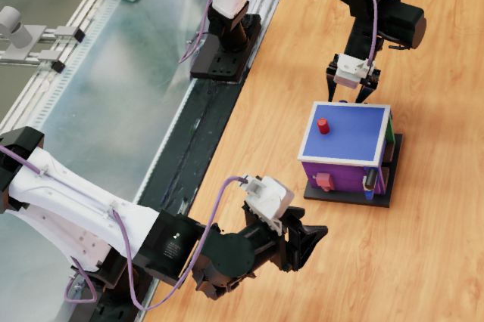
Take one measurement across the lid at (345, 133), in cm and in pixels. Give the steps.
True size ≈ 14.8 cm
Edge pixels: (307, 123), (383, 143)
Size in pixels = √((383 - 307)² + (143 - 123)²) = 79 px
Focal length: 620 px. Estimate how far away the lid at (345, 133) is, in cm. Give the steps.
Distance = focal length × true size / size in pixels = 620 × 14.8 / 79 = 116.2 cm
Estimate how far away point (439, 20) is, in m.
1.38
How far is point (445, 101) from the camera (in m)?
1.24
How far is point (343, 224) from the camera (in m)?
1.13
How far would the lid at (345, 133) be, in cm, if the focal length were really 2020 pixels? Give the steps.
Distance = focal length × true size / size in pixels = 2020 × 14.8 / 79 = 378.4 cm
